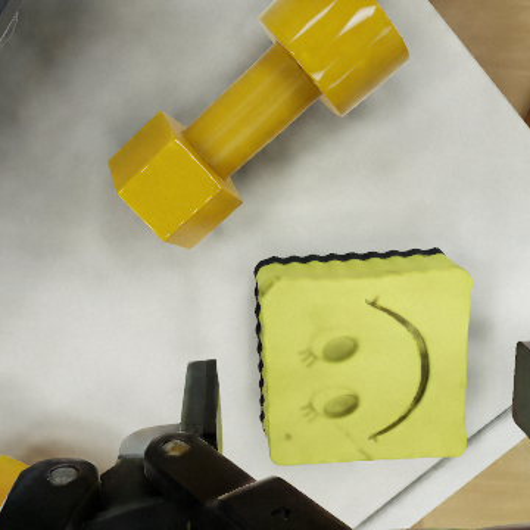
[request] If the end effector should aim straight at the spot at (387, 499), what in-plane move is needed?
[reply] 0.014 m right; 0.047 m down
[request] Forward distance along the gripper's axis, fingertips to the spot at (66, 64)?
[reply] Approximately 0.016 m
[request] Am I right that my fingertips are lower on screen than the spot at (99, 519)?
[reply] No
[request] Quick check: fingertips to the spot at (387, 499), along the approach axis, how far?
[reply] Approximately 0.012 m
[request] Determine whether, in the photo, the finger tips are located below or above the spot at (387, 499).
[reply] Above
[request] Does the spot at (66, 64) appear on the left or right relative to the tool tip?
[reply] Left
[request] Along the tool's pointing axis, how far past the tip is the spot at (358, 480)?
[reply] Approximately 0.012 m
